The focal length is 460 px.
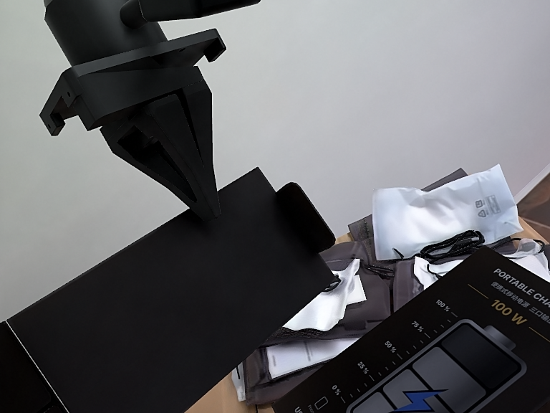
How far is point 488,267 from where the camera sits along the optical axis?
0.991 ft

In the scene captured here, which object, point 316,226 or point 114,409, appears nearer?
point 114,409

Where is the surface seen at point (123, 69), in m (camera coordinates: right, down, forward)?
(-0.078, -0.070, 0.238)

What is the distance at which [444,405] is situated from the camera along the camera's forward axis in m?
0.248

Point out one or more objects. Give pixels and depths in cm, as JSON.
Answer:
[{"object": "coiled black cable", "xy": [458, 236], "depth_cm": 63.3}, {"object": "white plastic packet", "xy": [449, 212], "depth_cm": 65.5}, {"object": "flat white rectangle", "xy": [307, 351], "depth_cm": 60.6}, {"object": "grey pouch", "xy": [260, 356], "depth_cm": 62.9}]

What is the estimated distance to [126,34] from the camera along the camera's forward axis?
0.249 meters

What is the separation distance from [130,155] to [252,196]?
84 millimetres

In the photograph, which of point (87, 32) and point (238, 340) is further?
point (238, 340)

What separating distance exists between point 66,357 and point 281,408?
13.3 centimetres

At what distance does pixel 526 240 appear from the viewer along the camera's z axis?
57.8cm

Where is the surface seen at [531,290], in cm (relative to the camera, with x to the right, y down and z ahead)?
(15.3, 5.0, 27.6)

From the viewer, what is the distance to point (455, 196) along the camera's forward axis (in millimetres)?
651

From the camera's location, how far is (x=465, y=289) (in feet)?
0.977

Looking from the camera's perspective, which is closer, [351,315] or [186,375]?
[186,375]

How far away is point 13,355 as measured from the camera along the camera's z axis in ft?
0.753

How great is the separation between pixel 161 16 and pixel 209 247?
0.143 meters

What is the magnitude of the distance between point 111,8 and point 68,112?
6.5 cm

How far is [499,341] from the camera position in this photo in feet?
0.857
